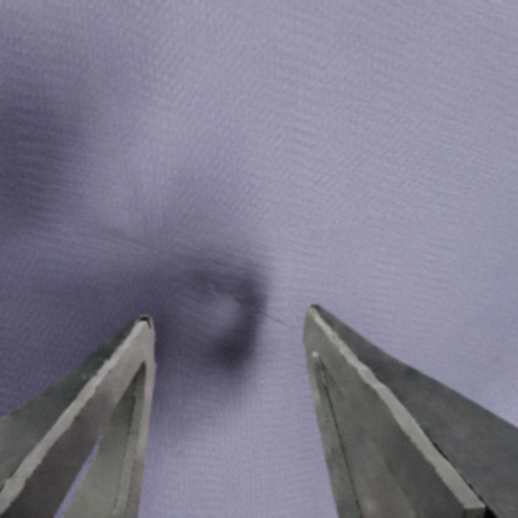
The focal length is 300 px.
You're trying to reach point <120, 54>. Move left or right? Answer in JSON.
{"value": "left"}

